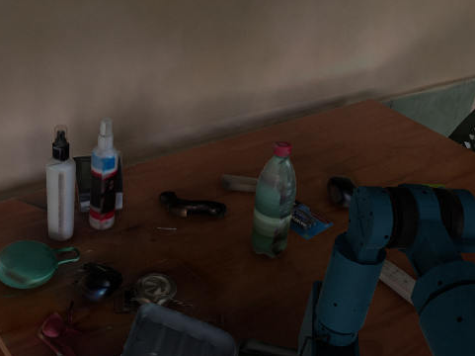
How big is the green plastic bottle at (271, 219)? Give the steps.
Physical span ≈ 17.9 cm
Endpoints: (266, 255), (281, 156)
Apparent span = √((281 − 266)² + (255 − 156)²) = 100 px
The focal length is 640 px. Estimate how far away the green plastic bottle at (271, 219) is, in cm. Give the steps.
Distance = focal length × physical span / apparent span = 640 × 17.9 / 100 = 114.6 cm
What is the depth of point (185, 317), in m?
0.876
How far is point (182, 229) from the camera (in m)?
1.177
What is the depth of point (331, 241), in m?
1.188
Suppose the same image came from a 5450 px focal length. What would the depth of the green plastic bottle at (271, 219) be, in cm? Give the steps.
Distance = focal length × physical span / apparent span = 5450 × 17.9 / 100 = 975.5 cm
